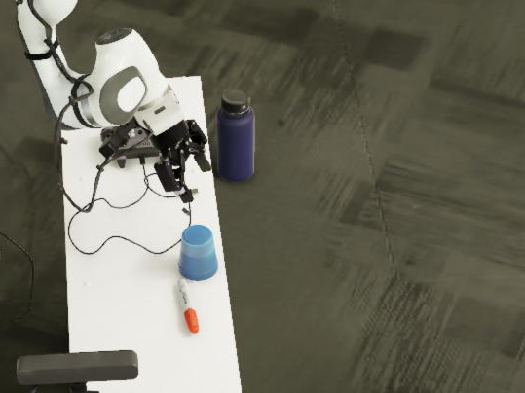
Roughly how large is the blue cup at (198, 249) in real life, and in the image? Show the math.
Real span ≈ 10.4 cm
Edges: (198, 224), (198, 281)
Span in pixels = 281 - 224 = 57 px
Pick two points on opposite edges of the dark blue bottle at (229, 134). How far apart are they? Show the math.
Real span ≈ 8.8 cm
Edges: (217, 134), (253, 134)
Span in pixels = 253 - 217 = 36 px
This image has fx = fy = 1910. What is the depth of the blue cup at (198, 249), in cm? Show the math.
Depth = focal length · real span / span in pixels = 1910 · 10.4 / 57 = 348.5 cm
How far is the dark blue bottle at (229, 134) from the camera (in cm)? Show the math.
Depth = focal length · real span / span in pixels = 1910 · 8.8 / 36 = 466.9 cm
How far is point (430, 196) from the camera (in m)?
4.602
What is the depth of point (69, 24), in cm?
518.6
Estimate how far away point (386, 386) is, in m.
4.136
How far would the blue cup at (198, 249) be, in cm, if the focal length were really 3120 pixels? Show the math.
Depth = focal length · real span / span in pixels = 3120 · 10.4 / 57 = 569.3 cm
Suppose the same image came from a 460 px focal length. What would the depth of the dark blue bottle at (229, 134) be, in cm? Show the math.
Depth = focal length · real span / span in pixels = 460 · 8.8 / 36 = 112.4 cm
